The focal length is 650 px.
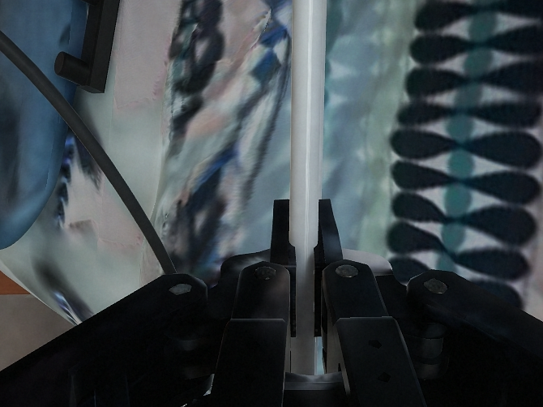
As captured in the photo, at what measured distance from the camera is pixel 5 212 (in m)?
0.823

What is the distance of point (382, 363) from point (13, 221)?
0.787m

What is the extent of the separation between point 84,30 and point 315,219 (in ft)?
2.339

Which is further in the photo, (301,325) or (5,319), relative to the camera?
(5,319)

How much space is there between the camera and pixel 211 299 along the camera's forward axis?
147 millimetres

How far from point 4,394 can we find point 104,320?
0.079ft

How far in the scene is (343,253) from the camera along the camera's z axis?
164 millimetres

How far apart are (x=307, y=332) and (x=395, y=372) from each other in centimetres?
5.5

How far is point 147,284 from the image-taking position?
0.142 meters

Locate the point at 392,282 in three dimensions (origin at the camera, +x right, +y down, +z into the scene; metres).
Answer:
(0.028, 0.018, 0.151)

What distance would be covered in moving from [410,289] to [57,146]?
730 millimetres

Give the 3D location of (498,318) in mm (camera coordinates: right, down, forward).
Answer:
(45, 23, 129)

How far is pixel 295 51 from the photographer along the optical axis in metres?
0.154

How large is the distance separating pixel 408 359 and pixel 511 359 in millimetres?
24

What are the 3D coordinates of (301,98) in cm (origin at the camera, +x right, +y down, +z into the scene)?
(0.7, -2.5, 15.4)

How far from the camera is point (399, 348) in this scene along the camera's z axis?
0.378 feet

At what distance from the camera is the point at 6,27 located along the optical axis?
80.9 centimetres

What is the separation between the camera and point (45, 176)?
0.804m

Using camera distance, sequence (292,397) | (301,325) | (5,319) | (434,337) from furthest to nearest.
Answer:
(5,319) > (301,325) > (434,337) > (292,397)

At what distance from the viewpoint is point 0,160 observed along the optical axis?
823mm

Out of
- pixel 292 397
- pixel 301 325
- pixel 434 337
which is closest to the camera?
pixel 292 397

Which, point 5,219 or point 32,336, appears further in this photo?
point 32,336

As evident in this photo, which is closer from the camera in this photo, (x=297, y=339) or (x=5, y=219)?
(x=297, y=339)
